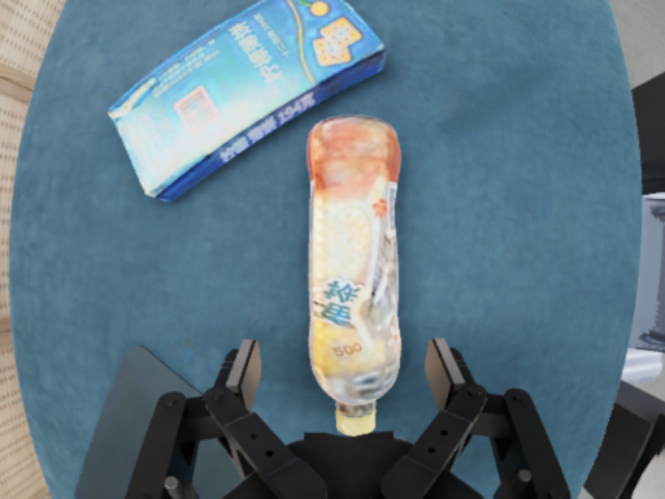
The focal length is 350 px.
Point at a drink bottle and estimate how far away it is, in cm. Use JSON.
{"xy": [342, 164], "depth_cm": 20.5}
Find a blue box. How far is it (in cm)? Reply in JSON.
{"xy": [231, 83], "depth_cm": 23.2}
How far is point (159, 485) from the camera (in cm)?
7.9
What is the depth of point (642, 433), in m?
0.27
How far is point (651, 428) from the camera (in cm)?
26.0
